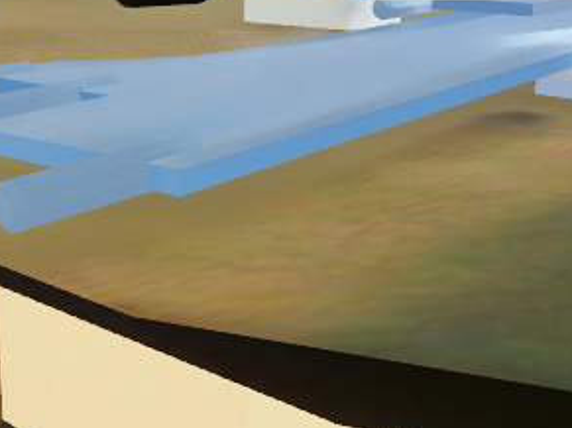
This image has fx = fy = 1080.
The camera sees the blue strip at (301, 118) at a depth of 11.4 cm.
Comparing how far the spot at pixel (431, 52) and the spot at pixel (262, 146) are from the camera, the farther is the spot at pixel (431, 52).
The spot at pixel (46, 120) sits 11.1 cm from the camera.
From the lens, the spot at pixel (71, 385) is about 118.6 cm away.
